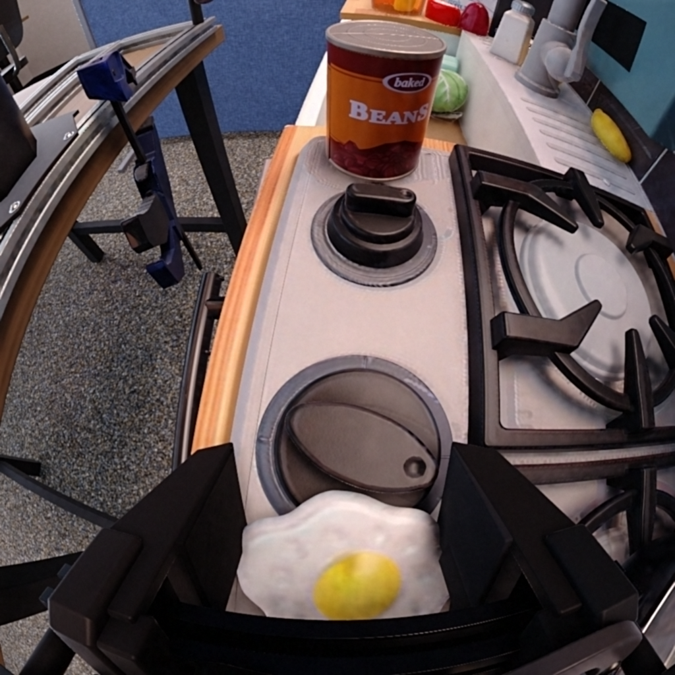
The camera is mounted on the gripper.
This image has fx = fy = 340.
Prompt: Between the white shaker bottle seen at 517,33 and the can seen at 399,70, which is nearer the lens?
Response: can

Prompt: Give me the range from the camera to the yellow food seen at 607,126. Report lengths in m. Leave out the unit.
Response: 0.178

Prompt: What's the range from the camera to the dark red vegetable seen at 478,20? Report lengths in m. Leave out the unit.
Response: 0.257

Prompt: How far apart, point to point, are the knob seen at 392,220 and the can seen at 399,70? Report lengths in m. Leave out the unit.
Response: 0.053

